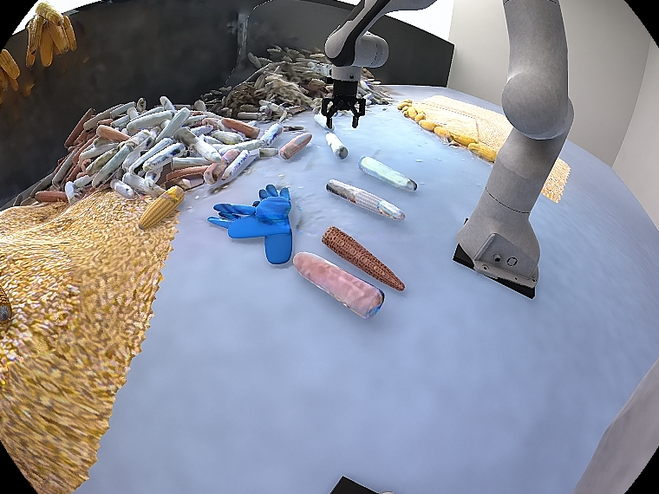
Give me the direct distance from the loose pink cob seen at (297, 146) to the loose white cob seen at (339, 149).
5.3 in

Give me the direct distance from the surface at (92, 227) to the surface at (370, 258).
25.2 in

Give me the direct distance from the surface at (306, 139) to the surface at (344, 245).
20.8 in

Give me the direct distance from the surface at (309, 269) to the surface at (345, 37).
20.8 in

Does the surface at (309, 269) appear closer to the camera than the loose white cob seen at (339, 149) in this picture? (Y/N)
Y

